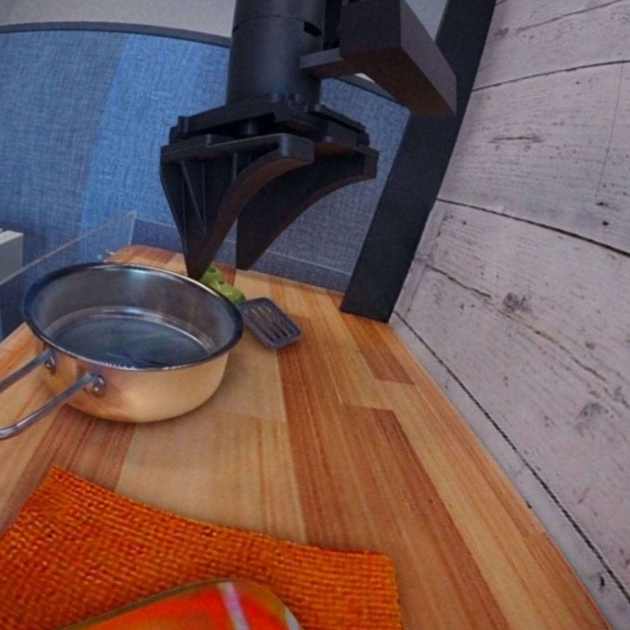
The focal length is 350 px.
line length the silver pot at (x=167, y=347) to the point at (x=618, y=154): 24.4 cm.
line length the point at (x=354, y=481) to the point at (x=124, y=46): 45.7 cm.
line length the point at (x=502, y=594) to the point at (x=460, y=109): 32.2 cm.
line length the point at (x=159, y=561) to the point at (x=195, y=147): 17.5 cm.
